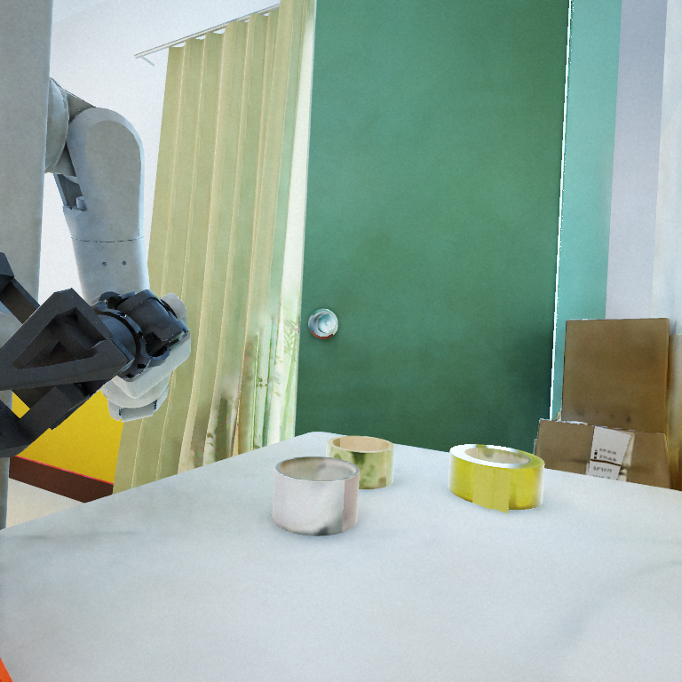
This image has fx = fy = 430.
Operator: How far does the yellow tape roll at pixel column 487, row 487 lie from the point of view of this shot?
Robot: 48cm
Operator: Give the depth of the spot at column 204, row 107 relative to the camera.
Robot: 189cm
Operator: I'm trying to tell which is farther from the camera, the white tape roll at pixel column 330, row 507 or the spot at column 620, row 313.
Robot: The spot at column 620, row 313
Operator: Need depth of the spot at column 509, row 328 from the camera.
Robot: 131cm
